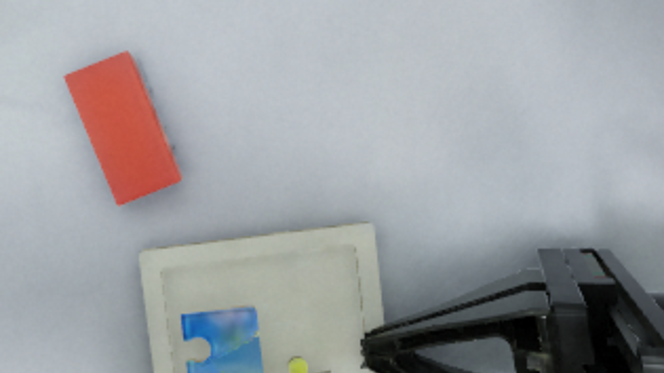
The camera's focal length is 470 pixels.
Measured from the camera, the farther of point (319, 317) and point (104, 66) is point (319, 317).
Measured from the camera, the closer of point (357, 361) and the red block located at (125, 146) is the red block located at (125, 146).
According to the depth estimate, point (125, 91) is 7.1 inches from the camera.
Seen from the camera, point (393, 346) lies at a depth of 8.8 inches.
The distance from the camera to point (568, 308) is 7.2 inches.
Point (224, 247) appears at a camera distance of 8.2 inches.
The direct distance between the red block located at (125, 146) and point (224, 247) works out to 2.5 inches.
